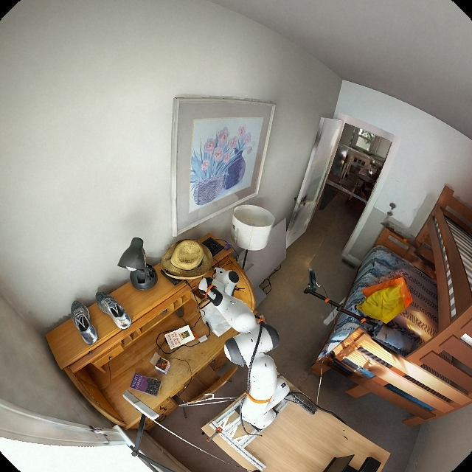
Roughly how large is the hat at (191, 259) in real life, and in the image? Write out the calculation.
True size ≈ 31.7 cm
Edge pixels: (161, 259), (213, 259)
Size in pixels = 213 − 161 = 52 px
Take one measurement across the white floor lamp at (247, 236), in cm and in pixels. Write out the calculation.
True size ≈ 29.3 cm
Edge pixels: (230, 231), (266, 243)
Size in pixels = √((266 − 230)² + (243 − 231)²) = 38 px
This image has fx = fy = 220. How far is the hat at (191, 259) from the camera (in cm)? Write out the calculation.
Depth = focal length × true size / size in pixels = 220 × 31.7 / 52 = 134.1 cm
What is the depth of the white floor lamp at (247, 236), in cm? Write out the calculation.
Depth = focal length × true size / size in pixels = 220 × 29.3 / 38 = 169.6 cm
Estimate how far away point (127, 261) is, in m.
0.783
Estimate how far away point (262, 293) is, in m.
2.586
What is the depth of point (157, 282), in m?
1.180
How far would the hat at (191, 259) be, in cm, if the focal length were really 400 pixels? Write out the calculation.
Depth = focal length × true size / size in pixels = 400 × 31.7 / 52 = 243.8 cm
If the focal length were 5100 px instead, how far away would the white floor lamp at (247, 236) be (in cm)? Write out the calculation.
Depth = focal length × true size / size in pixels = 5100 × 29.3 / 38 = 3932.4 cm
